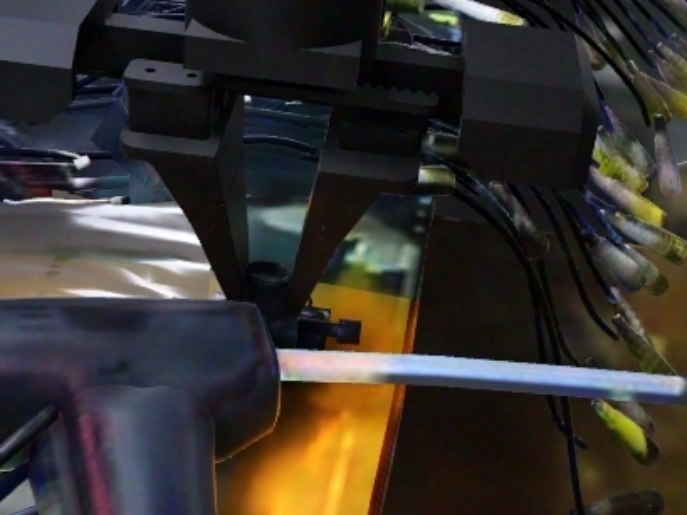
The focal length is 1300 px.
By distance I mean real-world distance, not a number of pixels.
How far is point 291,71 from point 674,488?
815 millimetres

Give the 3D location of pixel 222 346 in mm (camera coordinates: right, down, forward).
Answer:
(-36, 26, 386)

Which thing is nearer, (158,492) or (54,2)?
(158,492)

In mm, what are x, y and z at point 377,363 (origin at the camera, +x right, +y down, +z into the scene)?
(11, 33, 406)

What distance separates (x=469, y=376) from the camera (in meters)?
0.410

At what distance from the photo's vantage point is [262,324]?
0.400 m

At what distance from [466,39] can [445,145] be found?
16.3cm

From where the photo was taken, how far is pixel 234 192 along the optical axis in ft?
1.328

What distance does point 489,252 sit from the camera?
1.007m

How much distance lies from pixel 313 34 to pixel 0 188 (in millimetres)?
199

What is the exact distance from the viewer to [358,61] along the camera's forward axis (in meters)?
0.360

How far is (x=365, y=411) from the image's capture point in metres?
0.423

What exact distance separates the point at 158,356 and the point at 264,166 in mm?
167

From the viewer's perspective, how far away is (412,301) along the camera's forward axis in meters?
0.481

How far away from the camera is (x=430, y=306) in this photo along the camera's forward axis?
3.401 ft

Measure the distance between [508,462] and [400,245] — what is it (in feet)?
2.019

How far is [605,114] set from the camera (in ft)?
2.551

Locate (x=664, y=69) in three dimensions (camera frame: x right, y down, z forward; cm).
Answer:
(22.6, -13.3, 90.7)

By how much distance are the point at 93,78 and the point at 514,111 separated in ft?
0.790
